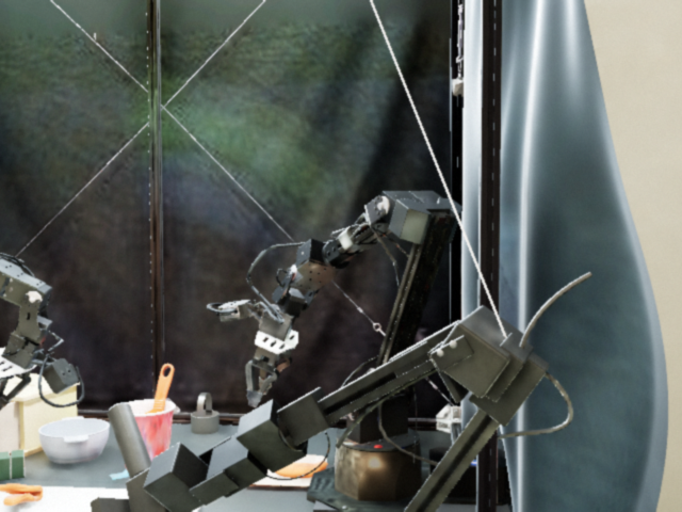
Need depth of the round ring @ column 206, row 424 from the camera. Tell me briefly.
Close to 1.58 m.
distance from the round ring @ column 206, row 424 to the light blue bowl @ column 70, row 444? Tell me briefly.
About 0.28 m.
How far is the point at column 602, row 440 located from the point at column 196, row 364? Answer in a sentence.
My estimate is 1.08 m.
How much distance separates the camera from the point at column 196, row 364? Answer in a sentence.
The point at column 196, row 364 sits about 1.67 m away.
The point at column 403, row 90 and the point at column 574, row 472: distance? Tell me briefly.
~0.99 m
